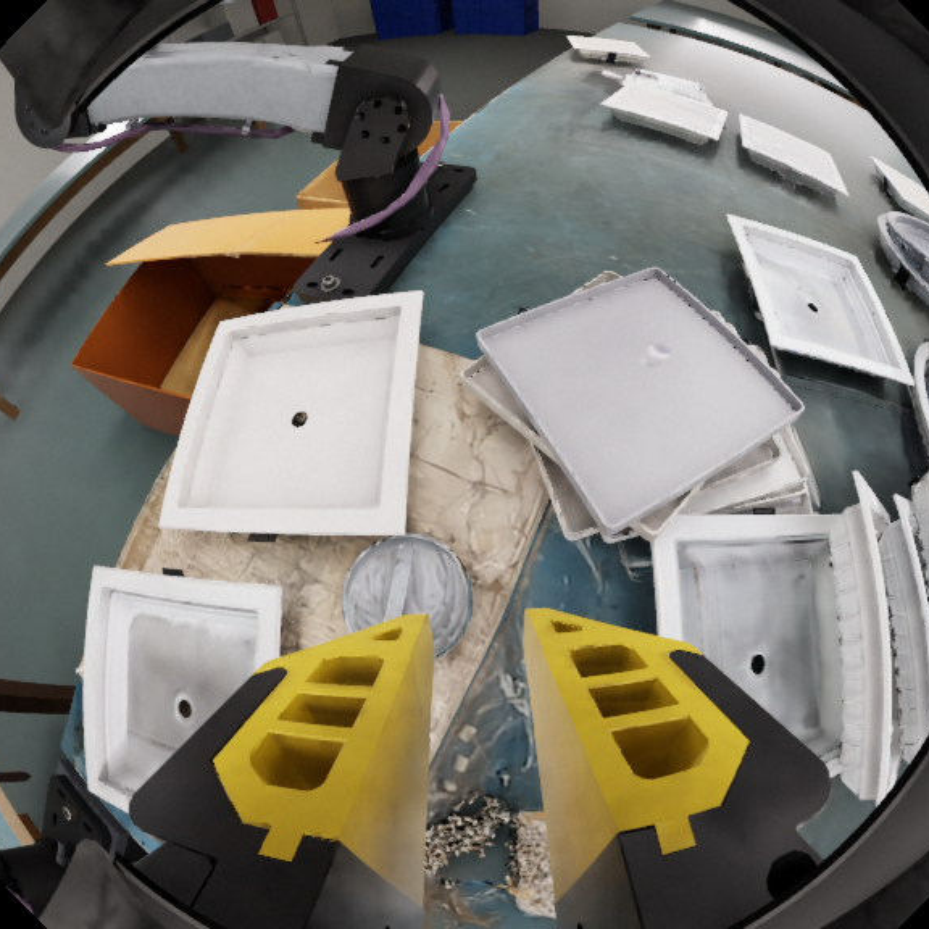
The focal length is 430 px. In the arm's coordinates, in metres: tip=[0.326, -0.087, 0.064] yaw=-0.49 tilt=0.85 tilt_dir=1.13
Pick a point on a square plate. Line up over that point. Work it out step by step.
Square plate: at (641, 402)
Going straight down, the gripper lands at: (495, 636)
Gap right in the picture ~ 0.074 m
Gap up in the picture ~ 0.094 m
Picture right, in the arm's axes = (cos(yaw), sin(yaw)) = (cos(-0.49), sin(-0.49)) = (0.882, -0.471)
Picture up, in the arm's axes = (-sin(yaw), cos(yaw)) = (0.471, 0.882)
Move = gap right * picture right + gap up * picture up = 0.074 * (0.882, -0.471) + 0.094 * (0.471, 0.882) = (0.110, 0.048) m
Target = tip + move = (0.326, -0.087) + (0.110, 0.048) = (0.436, -0.039) m
Length of the move = sqrt(0.110**2 + 0.048**2) = 0.120 m
Lined up before moving (within 0.02 m)? 0.120 >= 0.02, so no
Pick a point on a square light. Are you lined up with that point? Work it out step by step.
Square light: at (236, 420)
Going straight down, the gripper lands at: (495, 636)
Gap right in the picture ~ -0.152 m
Gap up in the picture ~ 0.126 m
Picture right, in the arm's axes = (cos(yaw), sin(yaw)) = (cos(-0.49), sin(-0.49)) = (0.882, -0.471)
Picture up, in the arm's axes = (-sin(yaw), cos(yaw)) = (0.471, 0.882)
Move = gap right * picture right + gap up * picture up = -0.152 * (0.882, -0.471) + 0.126 * (0.471, 0.882) = (-0.075, 0.183) m
Target = tip + move = (0.326, -0.087) + (-0.075, 0.183) = (0.251, 0.096) m
Length of the move = sqrt((-0.075)**2 + 0.183**2) = 0.198 m
Lined up (within 0.02 m)? 0.198 >= 0.02, so no
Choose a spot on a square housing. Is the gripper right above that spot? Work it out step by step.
Square housing: at (784, 274)
Going straight down, the gripper lands at: (495, 636)
Gap right in the picture ~ 0.263 m
Gap up in the picture ~ 0.239 m
Picture right, in the arm's axes = (cos(yaw), sin(yaw)) = (cos(-0.49), sin(-0.49)) = (0.882, -0.471)
Picture up, in the arm's axes = (-sin(yaw), cos(yaw)) = (0.471, 0.882)
Move = gap right * picture right + gap up * picture up = 0.263 * (0.882, -0.471) + 0.239 * (0.471, 0.882) = (0.345, 0.087) m
Target = tip + move = (0.326, -0.087) + (0.345, 0.087) = (0.671, 0.000) m
Length of the move = sqrt(0.345**2 + 0.087**2) = 0.356 m
Lined up (within 0.02 m)? 0.356 >= 0.02, so no
